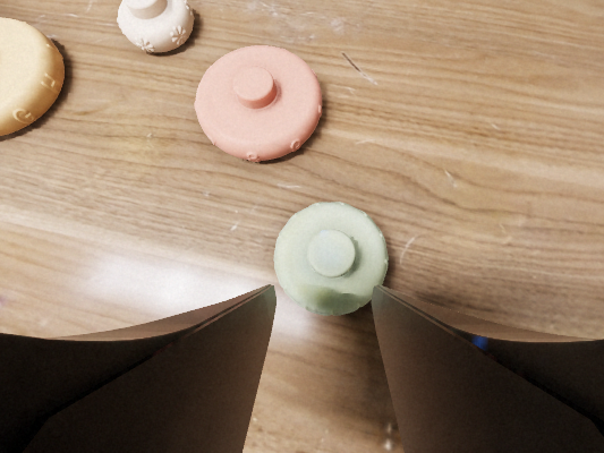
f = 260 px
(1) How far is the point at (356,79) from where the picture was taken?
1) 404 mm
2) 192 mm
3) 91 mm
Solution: 2
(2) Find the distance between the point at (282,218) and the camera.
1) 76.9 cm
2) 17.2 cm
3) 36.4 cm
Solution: 2
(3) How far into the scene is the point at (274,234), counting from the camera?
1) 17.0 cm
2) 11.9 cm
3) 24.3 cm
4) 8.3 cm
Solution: 1
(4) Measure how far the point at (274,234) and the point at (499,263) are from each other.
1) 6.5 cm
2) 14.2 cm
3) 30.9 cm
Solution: 2
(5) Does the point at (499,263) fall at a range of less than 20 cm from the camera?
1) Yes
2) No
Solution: 1
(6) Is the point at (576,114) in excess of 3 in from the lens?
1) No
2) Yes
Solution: 2
